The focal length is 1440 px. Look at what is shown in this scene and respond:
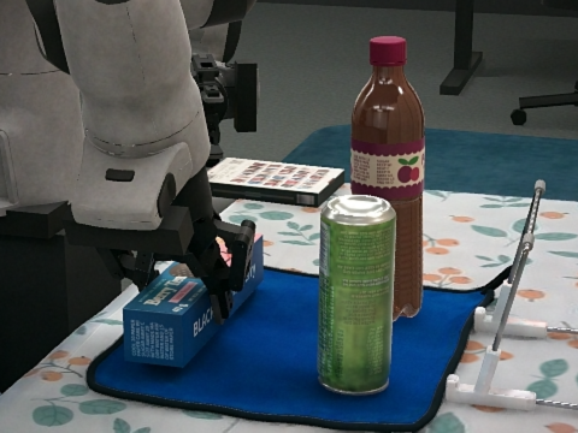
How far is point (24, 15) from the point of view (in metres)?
1.441

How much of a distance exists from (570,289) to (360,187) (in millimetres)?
252

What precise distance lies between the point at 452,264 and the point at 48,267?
421 mm

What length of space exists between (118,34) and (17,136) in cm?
53.2

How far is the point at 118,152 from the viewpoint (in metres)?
1.033

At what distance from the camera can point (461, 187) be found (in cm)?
163.8

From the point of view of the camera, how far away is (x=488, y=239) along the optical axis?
1.459 m

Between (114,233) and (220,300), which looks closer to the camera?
(114,233)

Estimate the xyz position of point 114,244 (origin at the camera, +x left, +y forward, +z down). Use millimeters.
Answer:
(127, 1050, 21)

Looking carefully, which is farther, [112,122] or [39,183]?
[39,183]

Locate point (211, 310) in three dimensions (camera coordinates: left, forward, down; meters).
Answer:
(0.063, 1.173, 0.077)

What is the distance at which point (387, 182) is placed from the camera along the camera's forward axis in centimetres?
119.0

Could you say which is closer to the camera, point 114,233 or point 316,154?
point 114,233

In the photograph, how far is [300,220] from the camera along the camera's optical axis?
151.6 centimetres

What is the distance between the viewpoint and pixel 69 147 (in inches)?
59.29

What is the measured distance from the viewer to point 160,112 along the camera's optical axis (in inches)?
40.03

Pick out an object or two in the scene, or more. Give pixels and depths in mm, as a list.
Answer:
- wire rack [454,392]: 1094 mm
- flat box [296,188]: 1571 mm
- green can [366,357]: 1085 mm

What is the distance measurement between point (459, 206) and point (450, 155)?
0.204 m
